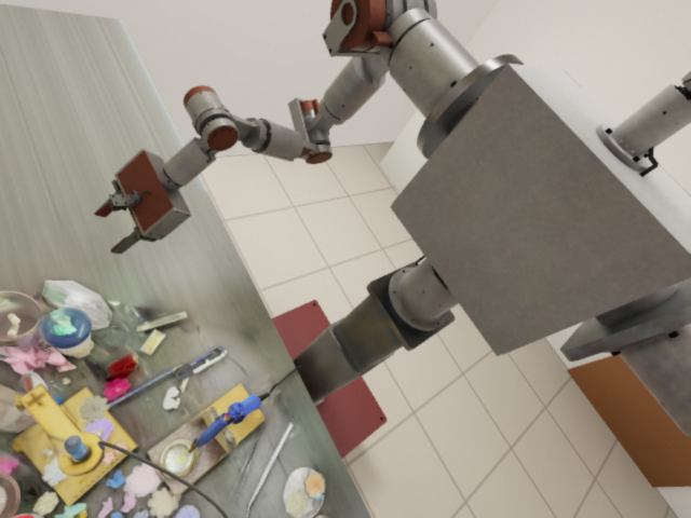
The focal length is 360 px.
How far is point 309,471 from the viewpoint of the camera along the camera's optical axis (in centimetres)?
80.2

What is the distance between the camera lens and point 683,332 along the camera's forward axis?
384 millimetres

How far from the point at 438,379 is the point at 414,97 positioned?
1.78 metres

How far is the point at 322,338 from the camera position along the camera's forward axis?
2.971 ft

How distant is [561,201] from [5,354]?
954mm

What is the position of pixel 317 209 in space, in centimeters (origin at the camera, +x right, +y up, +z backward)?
(-17.7, 31.6, -229.0)

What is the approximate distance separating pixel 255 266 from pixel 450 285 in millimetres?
1483

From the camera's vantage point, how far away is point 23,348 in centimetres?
68.5

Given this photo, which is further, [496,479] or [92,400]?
[496,479]

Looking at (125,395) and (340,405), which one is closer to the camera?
(125,395)

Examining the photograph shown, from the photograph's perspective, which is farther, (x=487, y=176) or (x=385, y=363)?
(x=385, y=363)

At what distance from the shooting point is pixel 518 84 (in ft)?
1.30

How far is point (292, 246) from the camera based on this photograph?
2.05 metres

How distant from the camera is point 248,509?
715mm

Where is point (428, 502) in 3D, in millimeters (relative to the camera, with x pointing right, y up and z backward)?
(378, -1114, -1629)

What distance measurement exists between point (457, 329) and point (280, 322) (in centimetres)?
128.9

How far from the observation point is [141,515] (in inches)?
25.28

